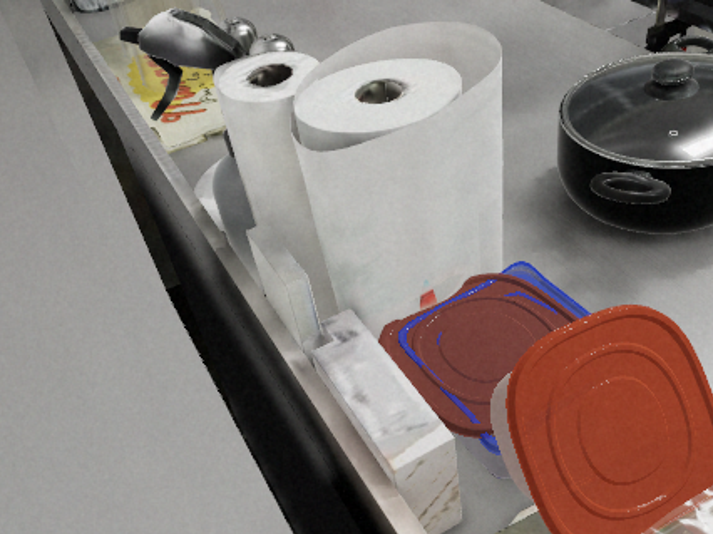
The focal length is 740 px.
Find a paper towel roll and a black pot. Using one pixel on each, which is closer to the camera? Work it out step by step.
Paper towel roll: pixel (397, 141), depth ≈ 56.1 cm
Black pot: pixel (708, 196), depth ≈ 81.2 cm
Comparison: 56.1 < 81.2
Closer: paper towel roll
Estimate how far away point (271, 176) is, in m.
0.663
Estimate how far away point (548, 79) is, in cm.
117.0
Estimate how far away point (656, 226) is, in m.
0.845
